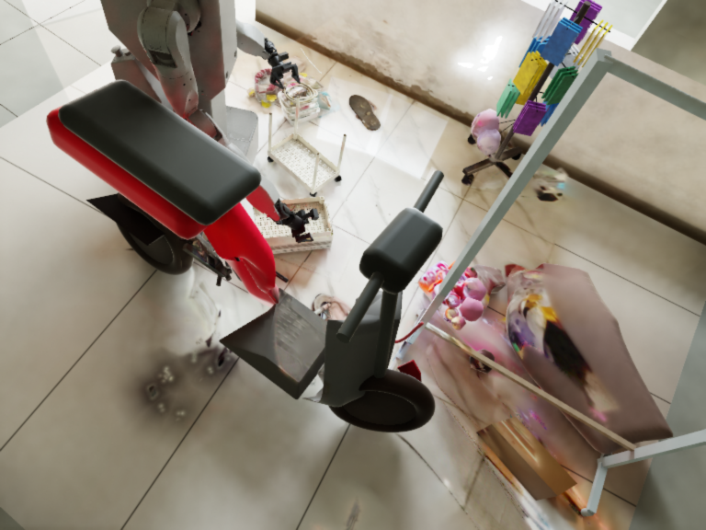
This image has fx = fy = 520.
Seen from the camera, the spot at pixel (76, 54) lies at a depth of 2.73 metres.
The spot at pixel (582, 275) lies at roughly 2.39 metres from the camera.
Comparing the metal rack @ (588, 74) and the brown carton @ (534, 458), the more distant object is the brown carton.
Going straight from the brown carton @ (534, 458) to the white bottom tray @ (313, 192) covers 1.47 metres.
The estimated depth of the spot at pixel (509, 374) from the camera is 1.93 metres.
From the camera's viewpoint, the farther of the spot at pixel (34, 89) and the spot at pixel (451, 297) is the spot at pixel (34, 89).
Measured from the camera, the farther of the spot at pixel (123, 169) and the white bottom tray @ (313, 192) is the white bottom tray @ (313, 192).
